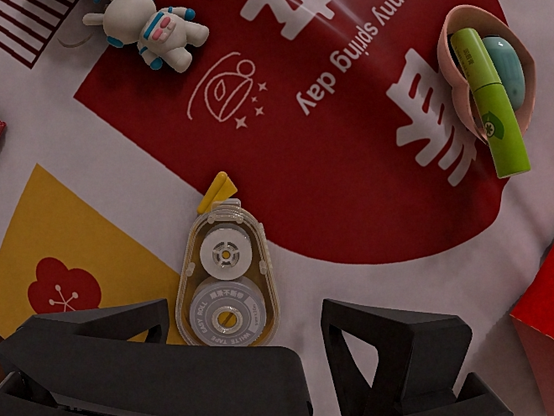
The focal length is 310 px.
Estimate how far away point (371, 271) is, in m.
0.151
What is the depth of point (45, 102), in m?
0.129
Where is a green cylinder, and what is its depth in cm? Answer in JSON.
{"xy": [499, 115], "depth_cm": 9.9}
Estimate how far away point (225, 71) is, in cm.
12.8
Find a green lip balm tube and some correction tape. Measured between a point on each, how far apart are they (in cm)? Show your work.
Green lip balm tube: at (461, 43), depth ≈ 10.6 cm
Correction tape: at (243, 303), depth ≈ 13.7 cm
Offset across the image ≈ 15.8 cm
Depth offset = 13.7 - 10.6 = 3.1 cm
Straight-line distance = √(offset across the image² + depth offset²) = √(15.8² + 3.1²) = 16.1 cm
